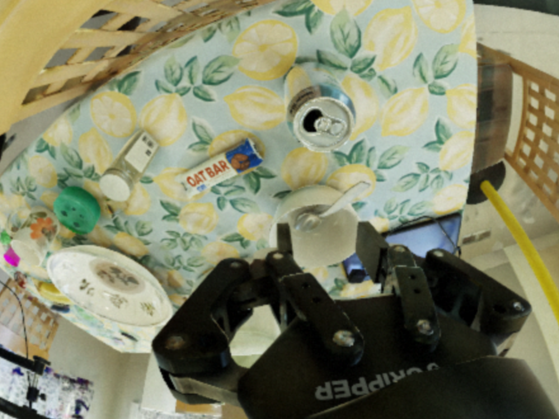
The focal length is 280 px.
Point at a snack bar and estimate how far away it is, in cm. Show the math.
Position in the image: (228, 163)
Opposite edges: (212, 157), (224, 180)
Apparent size = √((224 - 212)² + (180 - 157)²) = 26 px
Real size ≈ 3.8 cm
Distance from the camera = focal length × real size / apparent size = 280 × 3.8 / 26 = 40.9 cm
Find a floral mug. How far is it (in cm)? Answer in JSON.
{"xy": [46, 229], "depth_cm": 43.5}
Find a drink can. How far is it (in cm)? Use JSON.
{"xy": [323, 107], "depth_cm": 22.5}
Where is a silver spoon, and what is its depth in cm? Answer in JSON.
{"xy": [303, 221], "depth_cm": 47.8}
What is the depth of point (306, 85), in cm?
22.9
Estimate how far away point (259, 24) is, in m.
0.264
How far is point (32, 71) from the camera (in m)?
0.160
